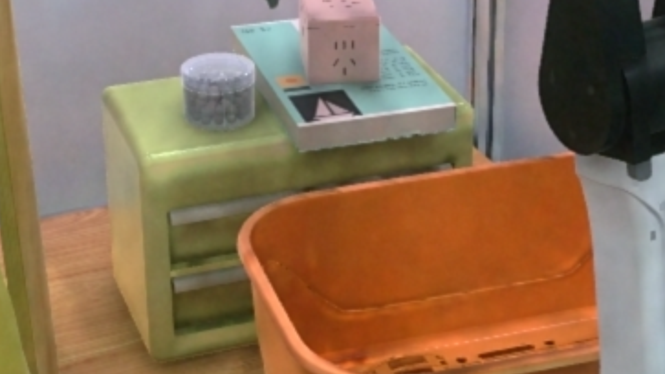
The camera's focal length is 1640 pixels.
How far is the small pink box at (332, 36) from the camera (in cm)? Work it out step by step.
Real span ≈ 6.7 cm
Edge pixels: (300, 36), (381, 36)
Span in the image = 381 − 300 = 81 px
Depth = focal length × real span ÷ span in the image = 1640 × 6.7 ÷ 81 = 135.7 cm
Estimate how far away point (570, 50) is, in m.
0.882
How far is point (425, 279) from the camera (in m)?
1.313
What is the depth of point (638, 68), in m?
0.876
